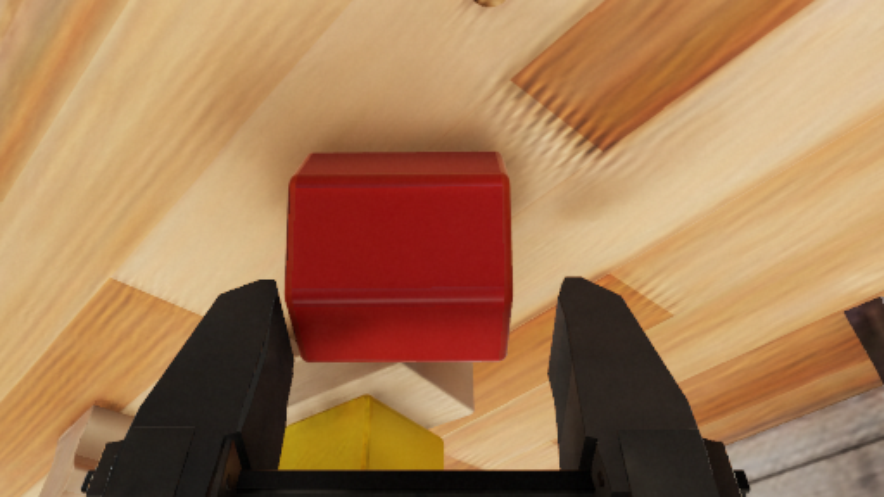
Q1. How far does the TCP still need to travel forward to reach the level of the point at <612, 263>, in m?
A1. Close to 0.035m.

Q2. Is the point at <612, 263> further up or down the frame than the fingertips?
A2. In the frame, the point at <612, 263> appears further up.

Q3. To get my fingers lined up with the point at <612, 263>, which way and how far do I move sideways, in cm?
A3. 4.6cm to the right or so.

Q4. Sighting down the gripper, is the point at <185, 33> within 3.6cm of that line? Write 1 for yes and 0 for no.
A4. 0

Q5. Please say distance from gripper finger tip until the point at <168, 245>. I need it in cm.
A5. Close to 7.1cm.

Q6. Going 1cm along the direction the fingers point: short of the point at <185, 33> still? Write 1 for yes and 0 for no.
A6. 1

